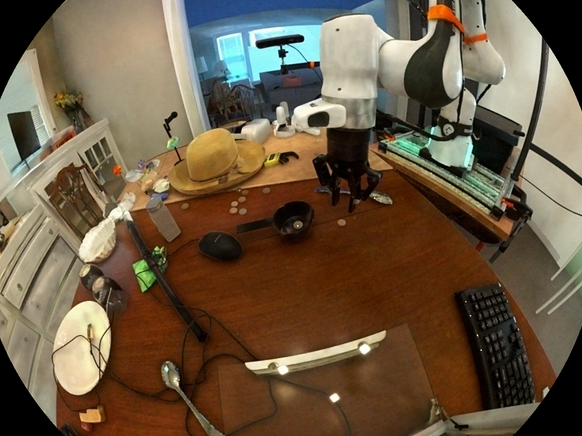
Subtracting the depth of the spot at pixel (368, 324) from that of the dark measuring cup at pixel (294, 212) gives 7 inches.
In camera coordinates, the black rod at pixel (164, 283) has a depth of 14 inches.
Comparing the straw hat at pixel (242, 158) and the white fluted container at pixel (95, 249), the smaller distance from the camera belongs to the white fluted container.
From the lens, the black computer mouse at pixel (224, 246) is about 16 inches away.
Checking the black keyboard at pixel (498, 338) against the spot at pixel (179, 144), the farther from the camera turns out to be the spot at pixel (179, 144).
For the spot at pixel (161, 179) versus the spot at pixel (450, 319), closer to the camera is the spot at pixel (450, 319).
